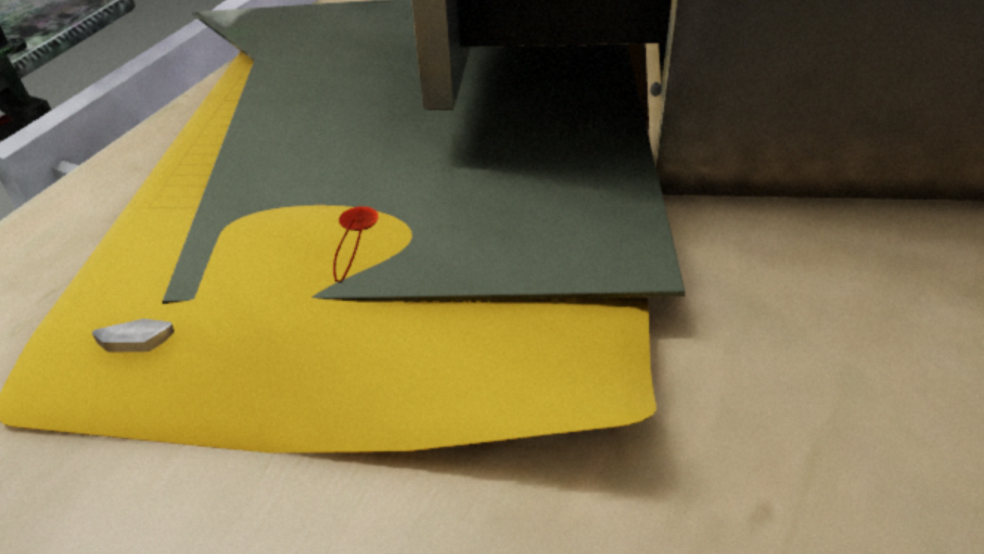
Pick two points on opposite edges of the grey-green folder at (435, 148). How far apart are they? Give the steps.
Real size ~ 20.6 cm
Endpoints: (218, 152), (650, 145)
Size in pixels = sqrt((650 - 218)**2 + (152 - 145)**2) = 432 px
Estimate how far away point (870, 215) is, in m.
0.345
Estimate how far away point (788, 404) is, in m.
0.279
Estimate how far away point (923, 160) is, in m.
0.334
